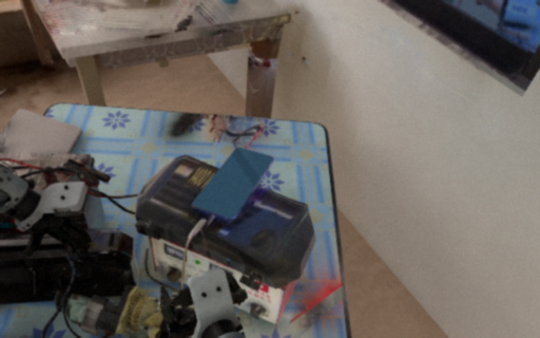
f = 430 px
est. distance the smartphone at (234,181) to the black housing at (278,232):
5.4 inches
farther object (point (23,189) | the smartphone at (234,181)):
the smartphone at (234,181)
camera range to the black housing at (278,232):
30.1 inches
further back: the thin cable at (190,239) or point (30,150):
point (30,150)
